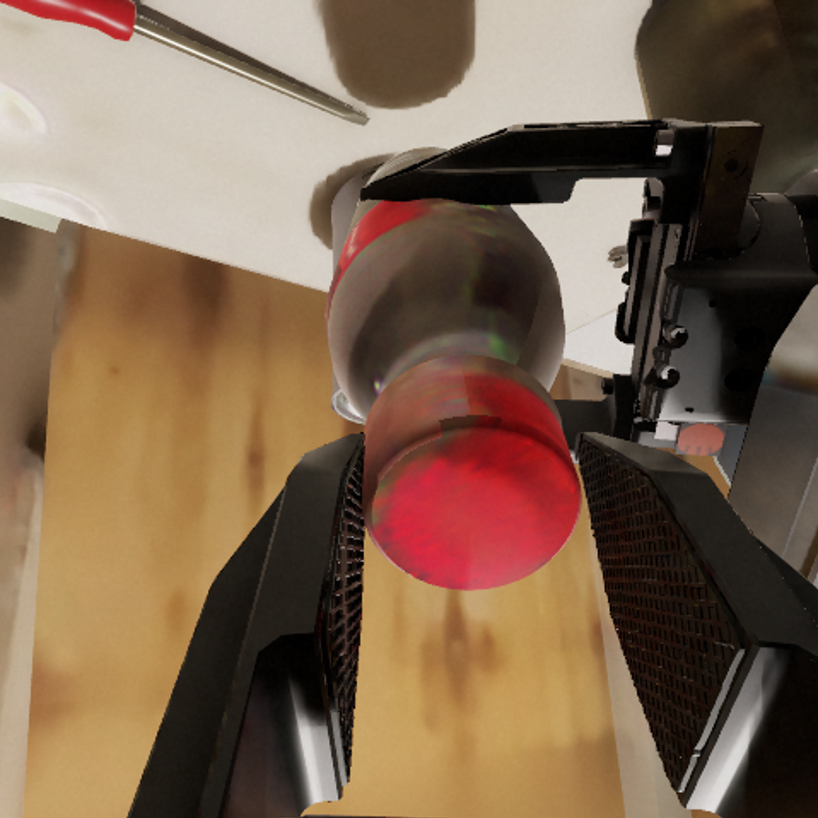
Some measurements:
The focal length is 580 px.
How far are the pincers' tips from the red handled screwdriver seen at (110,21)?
approx 24.5 cm
